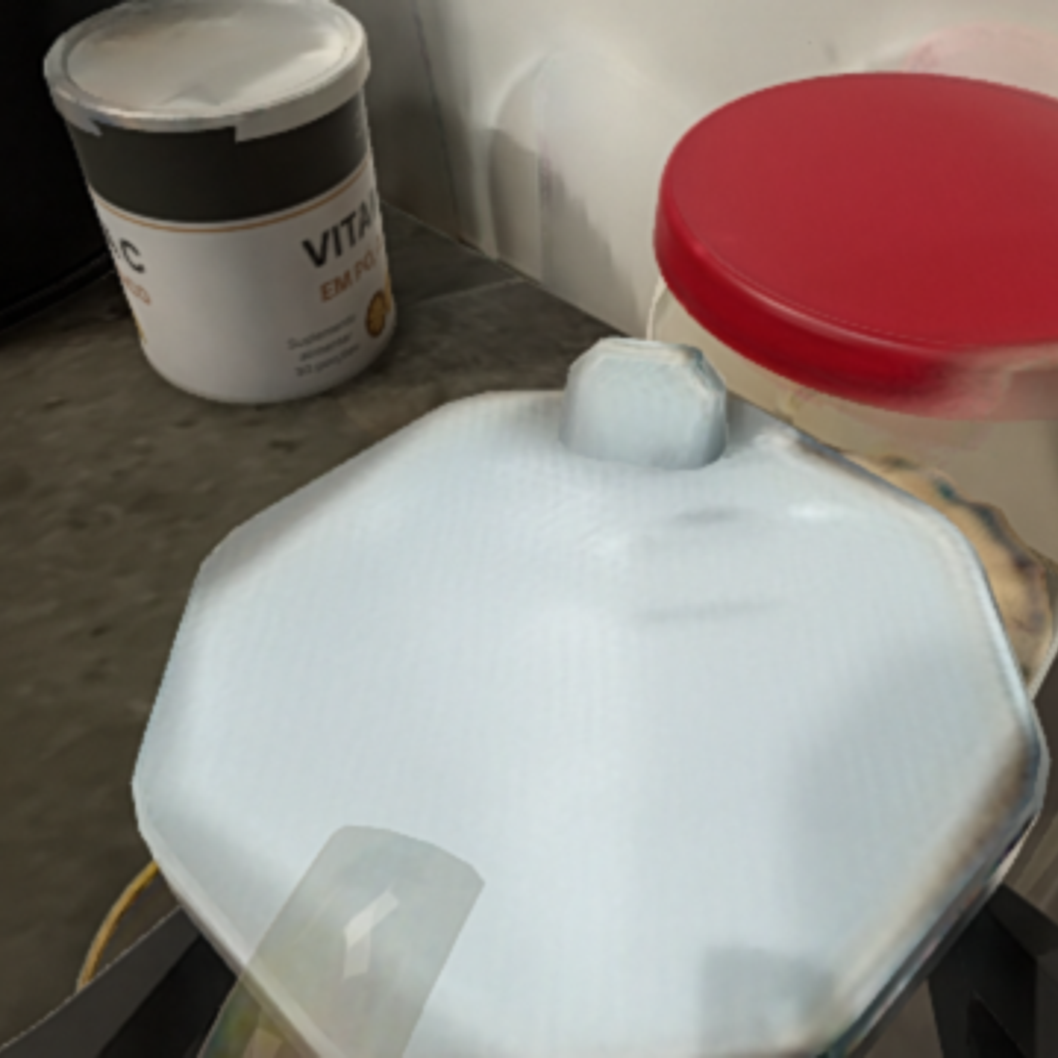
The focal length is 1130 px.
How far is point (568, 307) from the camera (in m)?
0.432
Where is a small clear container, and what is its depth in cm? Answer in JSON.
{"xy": [357, 944], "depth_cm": 6.0}
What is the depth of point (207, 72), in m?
0.335
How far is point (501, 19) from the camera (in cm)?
39.1
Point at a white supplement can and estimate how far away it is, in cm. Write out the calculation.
Position in the image: (295, 268)
Opposite edges: (118, 270), (381, 230)
Span in the image = sqrt((381 - 118)^2 + (270 - 230)^2) = 266 px
Real span: about 8.6 cm
Distance from the camera = focal length * real span / span in the image = 1130 * 8.6 / 266 = 36.5 cm
